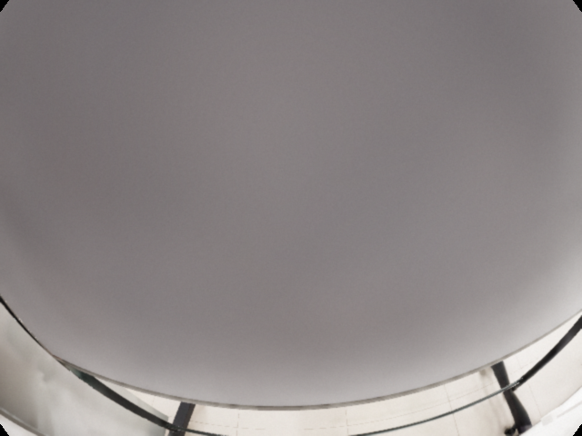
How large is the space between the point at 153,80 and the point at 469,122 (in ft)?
0.652

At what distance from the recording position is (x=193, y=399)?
35.5 centimetres

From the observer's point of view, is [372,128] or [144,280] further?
[144,280]

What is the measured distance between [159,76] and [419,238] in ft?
0.673

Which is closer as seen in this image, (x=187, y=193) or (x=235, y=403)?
(x=187, y=193)

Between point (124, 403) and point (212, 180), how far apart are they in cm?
110.5

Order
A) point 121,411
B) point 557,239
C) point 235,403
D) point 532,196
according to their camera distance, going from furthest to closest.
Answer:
point 121,411
point 235,403
point 557,239
point 532,196

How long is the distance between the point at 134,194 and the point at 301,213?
0.393 ft

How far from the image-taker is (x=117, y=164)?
13.9 centimetres

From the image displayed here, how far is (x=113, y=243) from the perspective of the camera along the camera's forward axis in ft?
0.568

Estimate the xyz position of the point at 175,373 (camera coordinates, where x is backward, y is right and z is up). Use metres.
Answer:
(-0.294, -0.176, -0.238)

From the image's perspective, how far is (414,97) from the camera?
4.64 inches

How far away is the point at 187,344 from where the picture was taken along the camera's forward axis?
0.795 ft

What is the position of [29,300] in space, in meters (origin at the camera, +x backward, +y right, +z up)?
(-0.253, -0.492, -0.155)

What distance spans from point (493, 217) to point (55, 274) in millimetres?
475

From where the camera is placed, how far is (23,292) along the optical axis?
24.3 cm

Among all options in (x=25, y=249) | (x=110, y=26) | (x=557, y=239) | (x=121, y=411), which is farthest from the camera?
(x=121, y=411)

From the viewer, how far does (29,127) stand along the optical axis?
11.7 cm

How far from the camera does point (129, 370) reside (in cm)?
31.7

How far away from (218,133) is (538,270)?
1.223 ft

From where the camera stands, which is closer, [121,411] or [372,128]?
[372,128]

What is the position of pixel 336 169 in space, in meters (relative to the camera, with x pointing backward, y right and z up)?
(-0.141, 0.027, 0.029)

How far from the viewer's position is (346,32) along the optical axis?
0.102 metres
